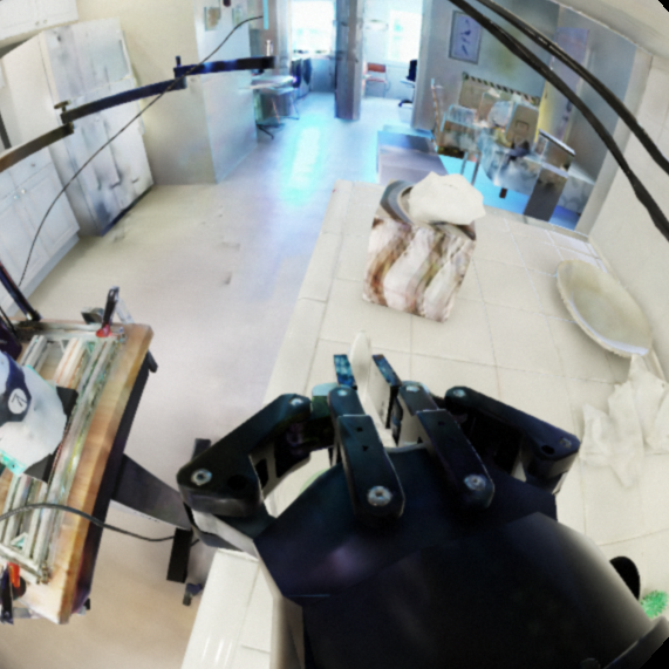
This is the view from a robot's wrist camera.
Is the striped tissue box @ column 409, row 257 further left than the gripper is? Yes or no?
no

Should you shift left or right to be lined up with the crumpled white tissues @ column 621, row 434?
right

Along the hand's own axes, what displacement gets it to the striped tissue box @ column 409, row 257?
9.7 centimetres to the right, 3.9 centimetres up and 20.4 centimetres forward

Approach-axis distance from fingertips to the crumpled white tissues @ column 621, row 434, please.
approx. 4.6 centimetres

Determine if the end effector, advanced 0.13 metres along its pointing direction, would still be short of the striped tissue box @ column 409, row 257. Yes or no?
yes

